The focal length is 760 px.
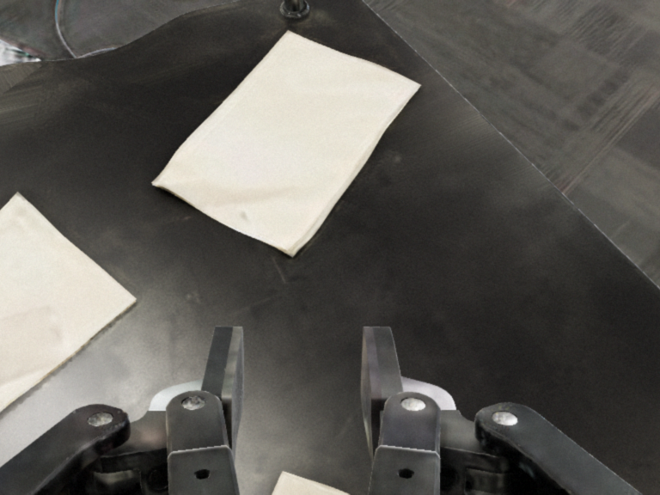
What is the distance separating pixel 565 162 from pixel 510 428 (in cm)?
174.4

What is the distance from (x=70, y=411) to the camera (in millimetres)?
385

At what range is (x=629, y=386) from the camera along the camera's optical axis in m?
0.400

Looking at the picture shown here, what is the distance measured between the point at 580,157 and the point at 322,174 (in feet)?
4.841

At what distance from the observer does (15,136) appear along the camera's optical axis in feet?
1.608

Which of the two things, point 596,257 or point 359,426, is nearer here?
point 359,426

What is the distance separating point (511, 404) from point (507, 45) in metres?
2.001

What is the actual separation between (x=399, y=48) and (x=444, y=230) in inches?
6.31

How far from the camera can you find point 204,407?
0.159 m

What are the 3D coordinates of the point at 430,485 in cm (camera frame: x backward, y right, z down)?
(-13.0, 1.7, 4.1)

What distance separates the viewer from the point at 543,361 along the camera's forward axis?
0.407m

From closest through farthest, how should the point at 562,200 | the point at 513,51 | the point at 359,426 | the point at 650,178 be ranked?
the point at 359,426
the point at 562,200
the point at 650,178
the point at 513,51

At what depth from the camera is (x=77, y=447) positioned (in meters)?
0.144

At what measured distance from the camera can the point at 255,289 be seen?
42.9 cm

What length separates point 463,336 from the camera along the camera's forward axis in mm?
415

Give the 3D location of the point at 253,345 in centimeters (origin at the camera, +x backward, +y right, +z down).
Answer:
(-40.9, -4.1, 5.3)

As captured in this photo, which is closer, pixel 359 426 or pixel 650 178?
pixel 359 426
